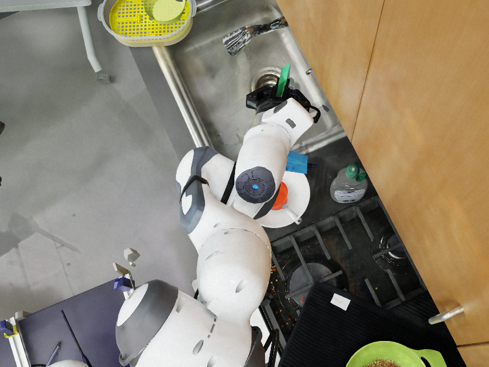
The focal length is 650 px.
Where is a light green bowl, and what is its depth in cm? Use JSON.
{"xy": [407, 355], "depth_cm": 141.9}
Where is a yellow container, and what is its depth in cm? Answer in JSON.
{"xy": [114, 23], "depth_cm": 183.5}
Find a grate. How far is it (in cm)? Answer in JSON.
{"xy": [375, 204], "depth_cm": 157.2}
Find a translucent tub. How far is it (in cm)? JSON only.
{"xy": [178, 33], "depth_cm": 177.9}
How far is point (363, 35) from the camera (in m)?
0.84
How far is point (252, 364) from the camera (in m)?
0.87
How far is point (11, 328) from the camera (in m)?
1.42
